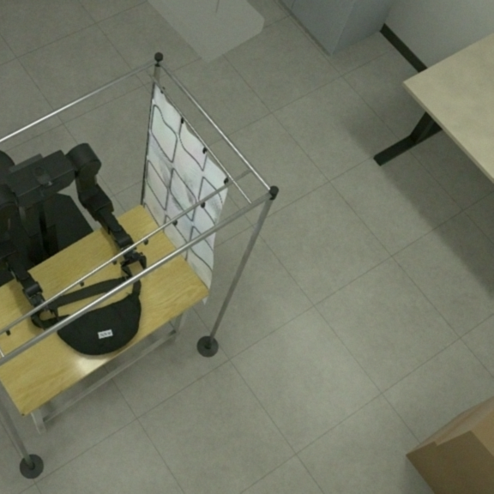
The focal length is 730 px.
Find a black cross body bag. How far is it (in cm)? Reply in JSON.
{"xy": [117, 328], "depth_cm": 324.5}
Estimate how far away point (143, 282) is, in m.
3.370
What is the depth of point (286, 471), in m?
3.780
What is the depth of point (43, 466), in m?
3.686
